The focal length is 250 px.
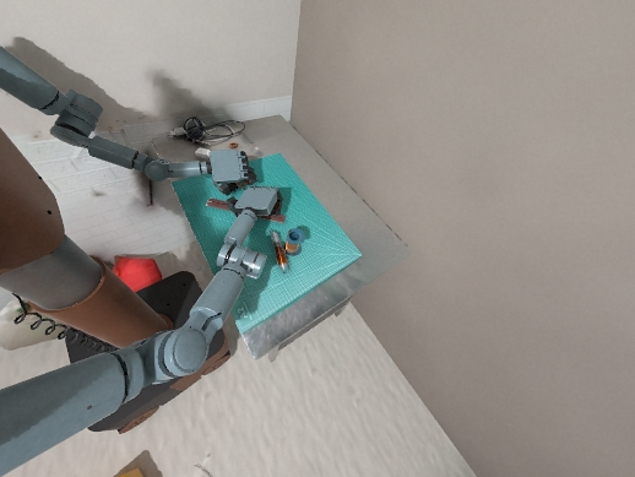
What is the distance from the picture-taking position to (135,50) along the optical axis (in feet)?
2.577

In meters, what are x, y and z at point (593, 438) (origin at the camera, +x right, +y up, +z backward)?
(0.783, -0.557, -0.747)

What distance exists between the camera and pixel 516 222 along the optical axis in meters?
0.657

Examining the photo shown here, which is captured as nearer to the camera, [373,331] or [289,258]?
[289,258]

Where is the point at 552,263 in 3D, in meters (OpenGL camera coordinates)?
(0.597, -0.056, -0.633)

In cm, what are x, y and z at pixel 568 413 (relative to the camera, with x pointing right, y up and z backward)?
(74.4, -51.2, -77.7)

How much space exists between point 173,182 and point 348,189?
2.215 feet

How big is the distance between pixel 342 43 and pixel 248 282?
0.908m

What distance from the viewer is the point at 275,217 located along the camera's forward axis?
86.9 centimetres

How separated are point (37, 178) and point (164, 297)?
87.2cm

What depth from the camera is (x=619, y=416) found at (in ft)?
2.188

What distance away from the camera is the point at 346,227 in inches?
36.22

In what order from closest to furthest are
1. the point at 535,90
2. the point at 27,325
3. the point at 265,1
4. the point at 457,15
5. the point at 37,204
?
the point at 37,204 → the point at 535,90 → the point at 457,15 → the point at 265,1 → the point at 27,325

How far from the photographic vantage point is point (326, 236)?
88.0 centimetres

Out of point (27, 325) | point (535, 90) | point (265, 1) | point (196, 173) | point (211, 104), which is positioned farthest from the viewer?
point (27, 325)

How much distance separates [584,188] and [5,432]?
0.963 m

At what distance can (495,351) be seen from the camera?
2.929 ft

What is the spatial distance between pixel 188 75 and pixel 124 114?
284 mm

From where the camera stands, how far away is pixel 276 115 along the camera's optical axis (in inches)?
49.11

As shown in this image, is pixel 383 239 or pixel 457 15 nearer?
pixel 457 15

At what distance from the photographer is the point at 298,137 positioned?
1174 mm

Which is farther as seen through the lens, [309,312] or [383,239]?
[383,239]

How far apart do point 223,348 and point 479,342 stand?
105.6 cm
